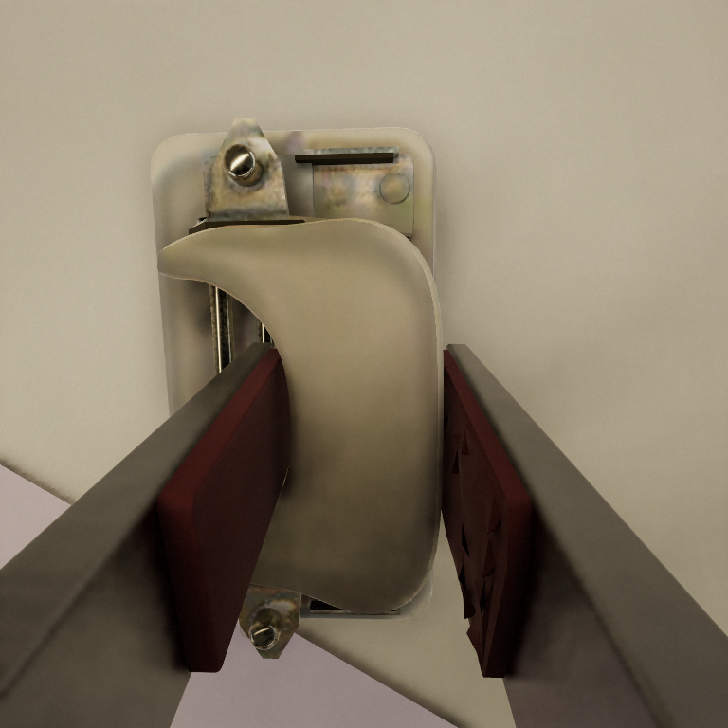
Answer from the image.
The point at [61, 236] is less than 0.05 metres from camera, true? no
Any idea how far the point at [555, 169] is from the point at [257, 263]? Straight line: 0.091 metres.
Check: the point at [257, 263] nearer than 0.1 metres to camera? yes
Give me the depth of the point at [669, 115]. Roughly 0.114 metres.
How far back from the point at [247, 399] is the point at [555, 169] along the optical axis? The point at [555, 169] is farther by 0.060 metres.
Camera distance of the point at [220, 391]? Depth: 0.055 metres.
Is it more than 0.3 metres from the camera to the point at [47, 495]? no
